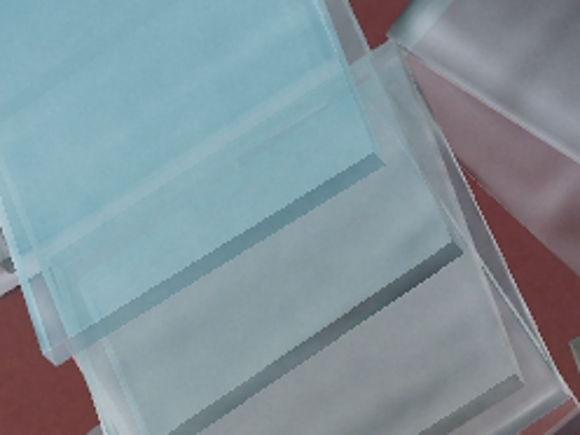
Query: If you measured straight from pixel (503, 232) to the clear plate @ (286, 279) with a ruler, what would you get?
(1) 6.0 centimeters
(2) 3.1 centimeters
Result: 2
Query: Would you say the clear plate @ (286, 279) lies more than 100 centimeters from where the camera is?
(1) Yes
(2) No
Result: 2
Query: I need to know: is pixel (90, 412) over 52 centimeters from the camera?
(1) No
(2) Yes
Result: 2
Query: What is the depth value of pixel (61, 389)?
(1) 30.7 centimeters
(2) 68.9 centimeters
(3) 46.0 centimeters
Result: 2
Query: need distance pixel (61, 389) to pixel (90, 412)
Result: 0.6 centimeters
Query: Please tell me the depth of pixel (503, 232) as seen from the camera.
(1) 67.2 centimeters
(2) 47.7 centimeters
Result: 1
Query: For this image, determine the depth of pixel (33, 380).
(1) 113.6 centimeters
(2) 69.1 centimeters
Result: 2
